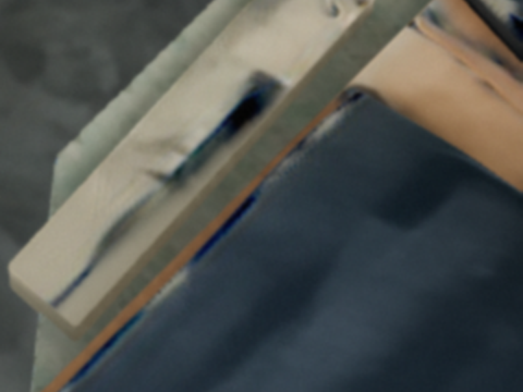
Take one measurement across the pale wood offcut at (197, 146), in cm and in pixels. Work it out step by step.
Physical span ~ 3.2 cm
Opposite edges: (153, 106), (227, 173)
Apparent span = sqrt((227 - 153)**2 + (173 - 106)**2) = 100 px
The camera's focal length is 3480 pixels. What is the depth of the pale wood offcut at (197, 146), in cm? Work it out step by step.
Depth = focal length * physical span / apparent span = 3480 * 3.2 / 100 = 111.4 cm
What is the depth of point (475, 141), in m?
1.104
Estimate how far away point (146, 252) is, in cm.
111.2
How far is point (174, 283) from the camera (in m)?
1.086
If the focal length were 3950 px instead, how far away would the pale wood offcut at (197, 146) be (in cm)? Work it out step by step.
Depth = focal length * physical span / apparent span = 3950 * 3.2 / 100 = 126.4 cm
